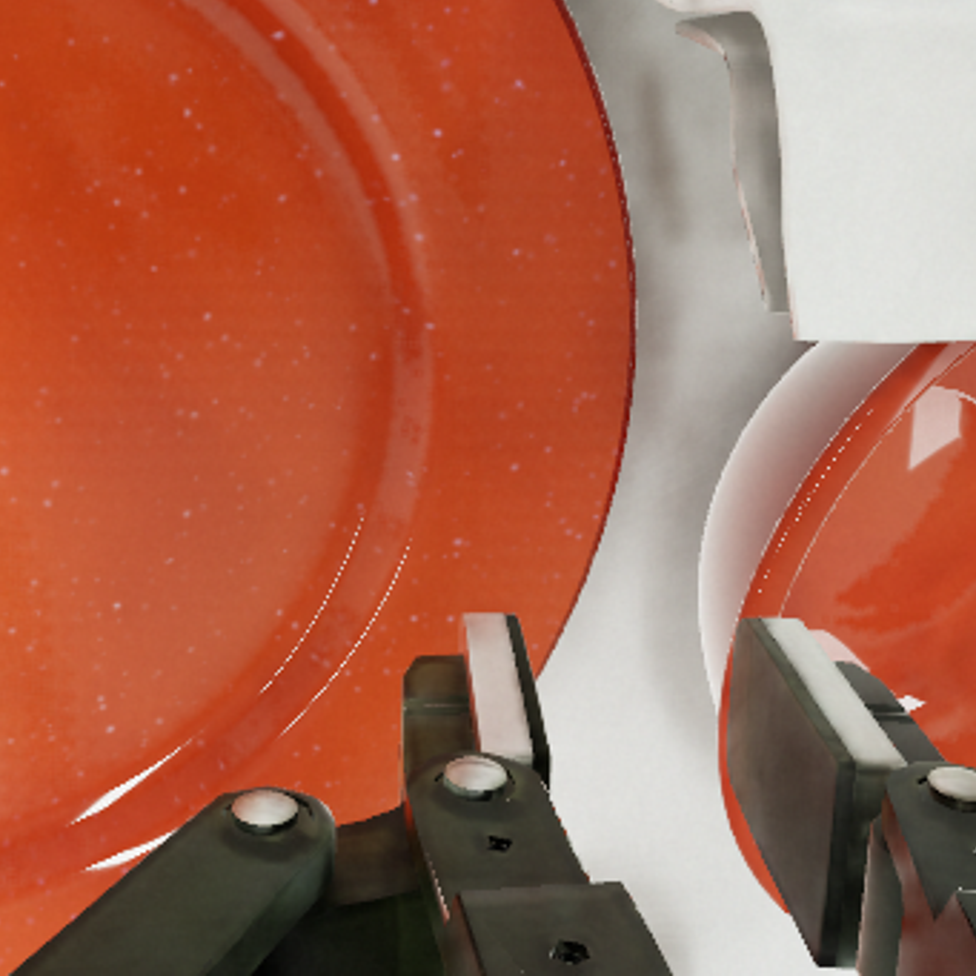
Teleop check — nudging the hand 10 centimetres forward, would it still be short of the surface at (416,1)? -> nope
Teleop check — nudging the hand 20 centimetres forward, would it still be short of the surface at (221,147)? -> nope
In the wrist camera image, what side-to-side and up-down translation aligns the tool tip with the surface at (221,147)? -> left: 5.4 centimetres, then up: 5.7 centimetres
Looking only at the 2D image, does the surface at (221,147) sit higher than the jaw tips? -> yep
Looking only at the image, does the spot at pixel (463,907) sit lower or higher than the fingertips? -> lower
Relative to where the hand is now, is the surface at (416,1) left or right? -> left
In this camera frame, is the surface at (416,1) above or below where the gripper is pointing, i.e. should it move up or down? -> up
